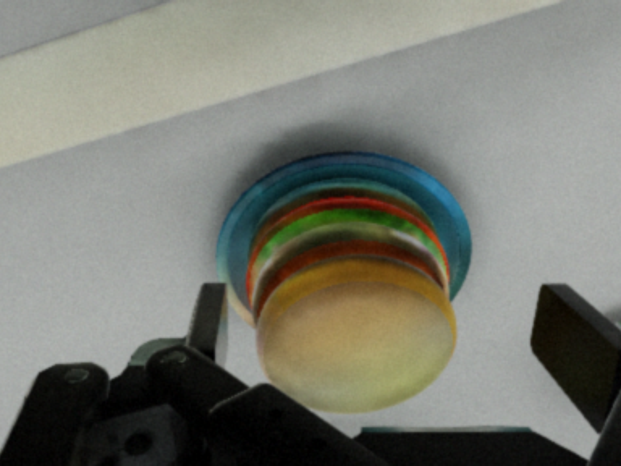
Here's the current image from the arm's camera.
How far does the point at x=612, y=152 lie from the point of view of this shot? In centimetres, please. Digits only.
22.4

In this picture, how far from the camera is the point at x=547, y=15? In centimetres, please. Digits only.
19.6

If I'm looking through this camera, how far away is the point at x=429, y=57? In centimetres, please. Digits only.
20.1

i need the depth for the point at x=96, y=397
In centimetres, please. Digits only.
10.0

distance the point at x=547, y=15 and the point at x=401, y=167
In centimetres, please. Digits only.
6.9

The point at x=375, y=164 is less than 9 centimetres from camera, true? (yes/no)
No

